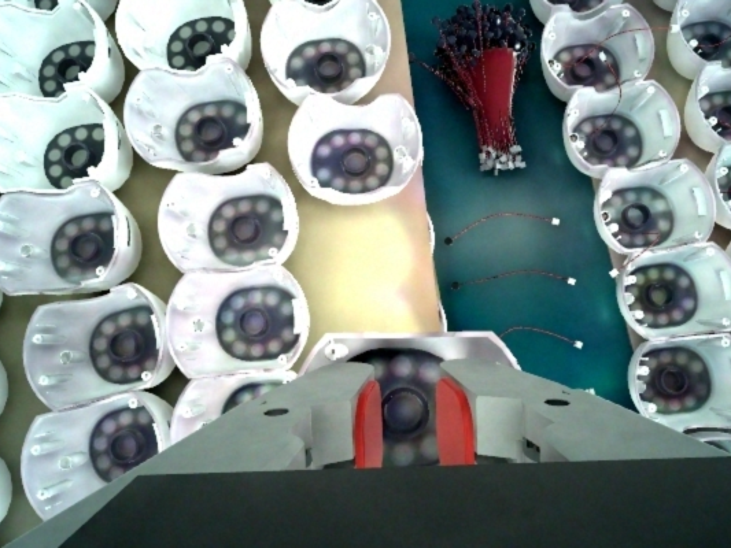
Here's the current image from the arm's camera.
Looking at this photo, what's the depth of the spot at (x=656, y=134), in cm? Around 36.8 centimetres.
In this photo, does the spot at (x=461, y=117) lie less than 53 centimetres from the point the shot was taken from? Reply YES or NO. YES
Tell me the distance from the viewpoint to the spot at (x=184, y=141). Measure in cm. The spot at (x=184, y=141) sits about 34.3 centimetres away.
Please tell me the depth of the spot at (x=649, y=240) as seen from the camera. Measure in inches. 14.5 inches, roughly.
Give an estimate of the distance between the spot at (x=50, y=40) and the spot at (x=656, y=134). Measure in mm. Close to 443 millimetres.
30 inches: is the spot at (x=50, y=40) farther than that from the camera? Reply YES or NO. NO
